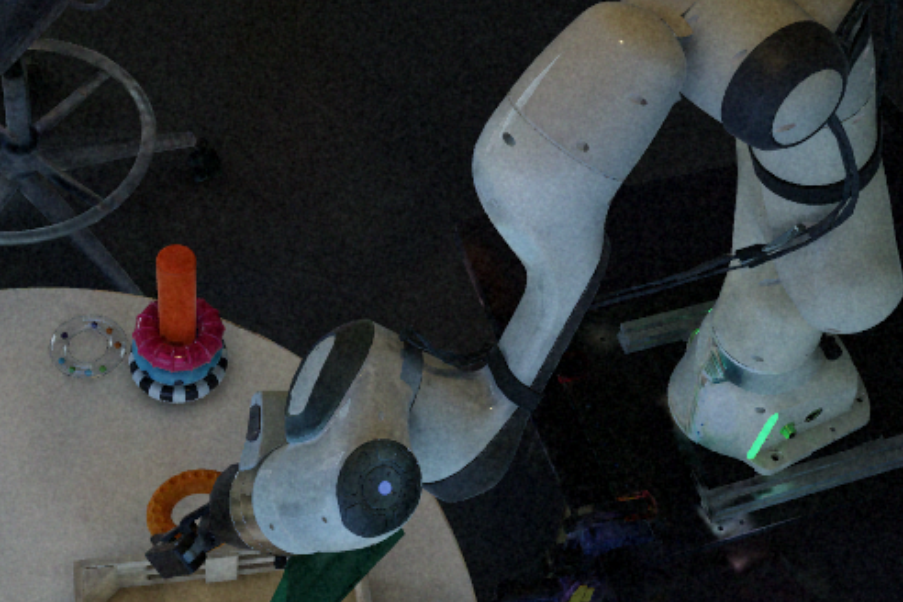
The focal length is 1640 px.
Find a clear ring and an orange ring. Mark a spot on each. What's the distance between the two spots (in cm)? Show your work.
Clear ring: pixel (111, 364), depth ≈ 178.2 cm
Orange ring: pixel (162, 498), depth ≈ 148.6 cm
Difference in the image plane ≈ 14.1 cm
Depth difference = 178.2 − 148.6 = 29.6 cm
Distance = √(difference in the image plane² + depth difference²) = √(14.1² + 29.6²) = 32.8 cm
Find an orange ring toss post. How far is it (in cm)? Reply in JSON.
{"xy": [180, 278], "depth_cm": 165.8}
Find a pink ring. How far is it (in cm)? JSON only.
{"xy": [204, 342], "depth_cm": 174.0}
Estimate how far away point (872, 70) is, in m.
1.357
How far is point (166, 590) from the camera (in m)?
1.634
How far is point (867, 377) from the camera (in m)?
1.877
